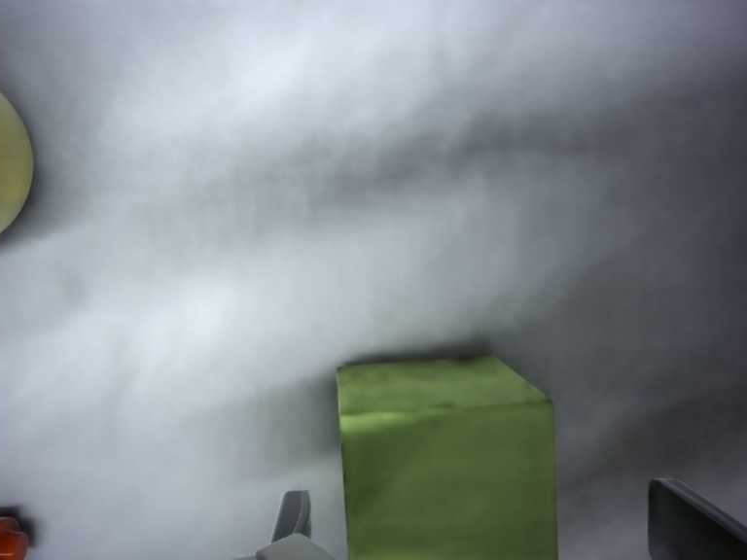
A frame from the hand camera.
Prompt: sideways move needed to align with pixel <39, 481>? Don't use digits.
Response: Left: fourteen centimetres.

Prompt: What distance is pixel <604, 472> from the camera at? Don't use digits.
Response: Twenty-one centimetres.

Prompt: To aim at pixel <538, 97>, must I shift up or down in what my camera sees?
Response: Up.

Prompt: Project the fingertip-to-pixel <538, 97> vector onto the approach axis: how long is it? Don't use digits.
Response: Four centimetres.

